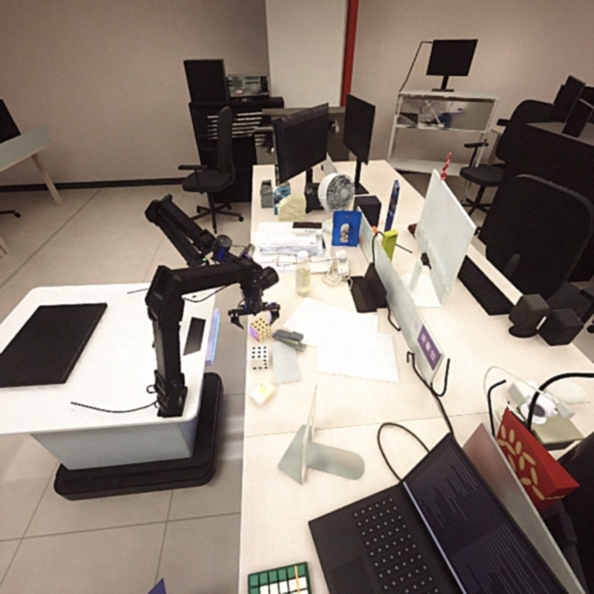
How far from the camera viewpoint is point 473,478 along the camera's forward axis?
1.897 ft

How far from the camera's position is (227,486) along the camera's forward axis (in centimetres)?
144.5

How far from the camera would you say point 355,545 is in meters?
0.667

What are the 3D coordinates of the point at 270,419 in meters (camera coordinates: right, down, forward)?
(-0.078, 0.361, 0.909)

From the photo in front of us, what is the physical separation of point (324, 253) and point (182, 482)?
1.225 m

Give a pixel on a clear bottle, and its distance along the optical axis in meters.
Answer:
[303,289], 1.307 meters

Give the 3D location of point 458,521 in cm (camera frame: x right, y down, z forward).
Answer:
(31.8, 44.3, 60.6)

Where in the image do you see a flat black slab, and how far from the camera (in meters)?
[41, 354], 1.052 meters

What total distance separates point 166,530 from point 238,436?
0.477 meters

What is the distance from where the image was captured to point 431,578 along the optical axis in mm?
624

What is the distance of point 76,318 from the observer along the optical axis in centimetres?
118.6

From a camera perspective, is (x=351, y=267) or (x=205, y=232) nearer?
(x=205, y=232)

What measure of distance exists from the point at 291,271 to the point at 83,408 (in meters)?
0.935

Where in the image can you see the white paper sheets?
(315, 314)

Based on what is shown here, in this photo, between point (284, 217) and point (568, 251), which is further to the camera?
point (284, 217)

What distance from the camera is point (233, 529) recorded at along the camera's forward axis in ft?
4.329

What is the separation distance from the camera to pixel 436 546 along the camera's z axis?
65.1cm

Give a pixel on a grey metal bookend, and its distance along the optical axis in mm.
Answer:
[308, 458], 821 mm

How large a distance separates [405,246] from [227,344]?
4.264 ft

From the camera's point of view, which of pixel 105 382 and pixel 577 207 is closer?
pixel 105 382

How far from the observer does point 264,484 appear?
77.7 centimetres

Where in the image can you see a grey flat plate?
[285, 357]
